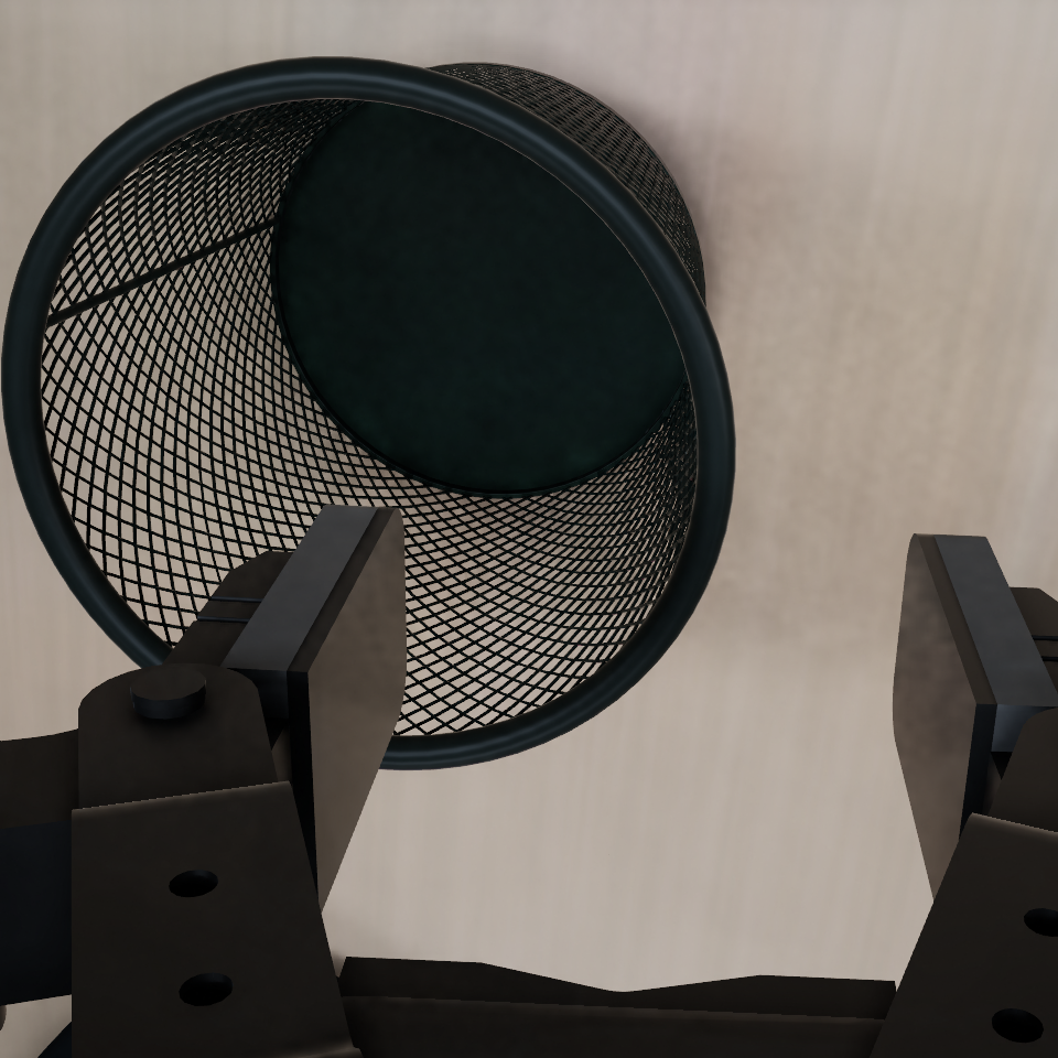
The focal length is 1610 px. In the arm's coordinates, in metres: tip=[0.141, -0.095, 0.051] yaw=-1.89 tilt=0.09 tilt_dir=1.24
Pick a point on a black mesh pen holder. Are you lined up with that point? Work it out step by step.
Black mesh pen holder: at (454, 212)
Where the gripper would land: (699, 467)
Gap right in the image ~ -0.054 m
Gap up in the image ~ 0.010 m
Image right, in the arm's axes = (cos(yaw), sin(yaw)) = (cos(-1.89), sin(-1.89)) = (-0.314, -0.949)
Image up, in the arm's axes = (-sin(yaw), cos(yaw)) = (0.949, -0.314)
Move = gap right * image right + gap up * image up = -0.054 * (-0.314, -0.949) + 0.010 * (0.949, -0.314) = (0.026, 0.048) m
New position = tip + move = (0.141, -0.095) + (0.026, 0.048) = (0.167, -0.047) m
Length of the move = sqrt(0.026**2 + 0.048**2) = 0.055 m
Lined up (within 0.02 m)? 0.055 >= 0.02, so no
